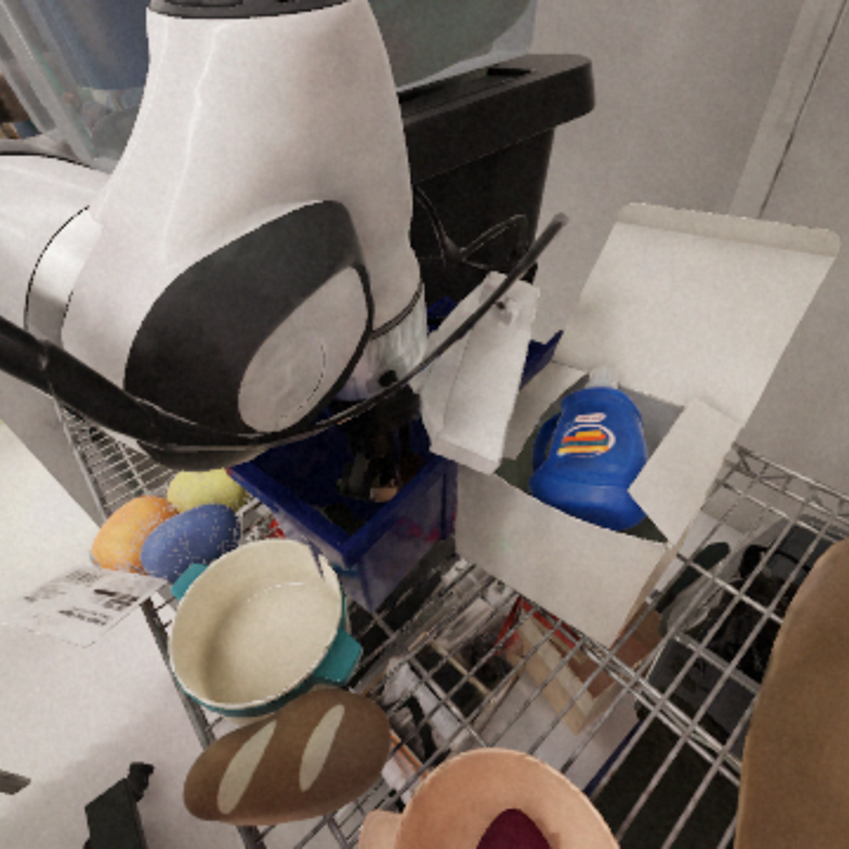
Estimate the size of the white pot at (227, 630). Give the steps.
Physical size ≈ 13.4 cm
Edges: (170, 663), (344, 598)
Size in the image = √((344 - 170)² + (663 - 598)²) = 186 px
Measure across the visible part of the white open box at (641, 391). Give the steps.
Physical size ≈ 30.8 cm
Edges: (516, 589), (751, 219)
Size in the image = √((751 - 516)² + (589 - 219)²) = 438 px
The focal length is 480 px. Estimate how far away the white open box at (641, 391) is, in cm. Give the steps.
Distance from the camera = focal length × physical size / size in the image = 480 × 30.8 / 438 = 33.8 cm
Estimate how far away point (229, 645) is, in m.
0.386
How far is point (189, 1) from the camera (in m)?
0.138
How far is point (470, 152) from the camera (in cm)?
41.2
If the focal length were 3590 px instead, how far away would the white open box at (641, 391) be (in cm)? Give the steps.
Distance from the camera = focal length × physical size / size in the image = 3590 × 30.8 / 438 = 252.4 cm
